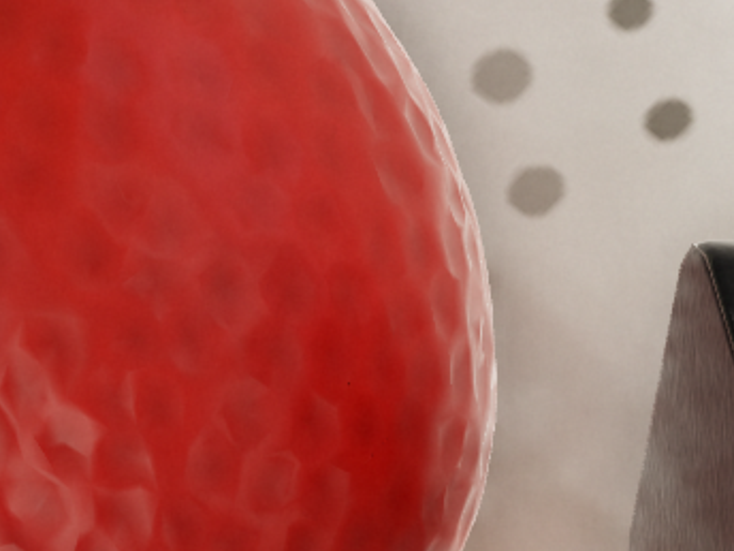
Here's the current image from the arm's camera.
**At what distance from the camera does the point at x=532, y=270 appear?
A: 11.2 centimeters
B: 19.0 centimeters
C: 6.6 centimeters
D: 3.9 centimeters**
A

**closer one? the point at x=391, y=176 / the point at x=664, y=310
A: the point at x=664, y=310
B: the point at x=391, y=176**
B

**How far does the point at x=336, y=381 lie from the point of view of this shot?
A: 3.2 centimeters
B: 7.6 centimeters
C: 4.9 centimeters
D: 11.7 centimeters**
B

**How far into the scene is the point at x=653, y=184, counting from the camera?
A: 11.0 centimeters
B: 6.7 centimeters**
A

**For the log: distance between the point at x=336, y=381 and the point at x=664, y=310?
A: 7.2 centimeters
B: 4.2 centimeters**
B

